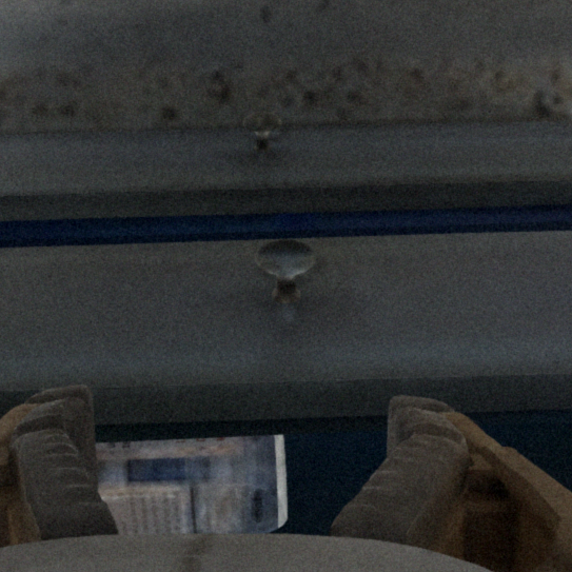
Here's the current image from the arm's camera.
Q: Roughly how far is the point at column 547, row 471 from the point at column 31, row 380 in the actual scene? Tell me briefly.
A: Just about 12.8 inches.
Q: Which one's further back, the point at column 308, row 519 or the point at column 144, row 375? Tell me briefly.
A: The point at column 308, row 519.
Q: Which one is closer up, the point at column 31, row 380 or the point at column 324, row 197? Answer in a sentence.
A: The point at column 31, row 380 is closer.
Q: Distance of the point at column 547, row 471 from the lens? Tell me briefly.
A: Roughly 19.4 inches.
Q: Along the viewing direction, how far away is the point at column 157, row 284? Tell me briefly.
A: About 15.7 inches from the camera.
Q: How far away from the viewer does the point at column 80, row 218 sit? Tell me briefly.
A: Roughly 20.8 inches from the viewpoint.
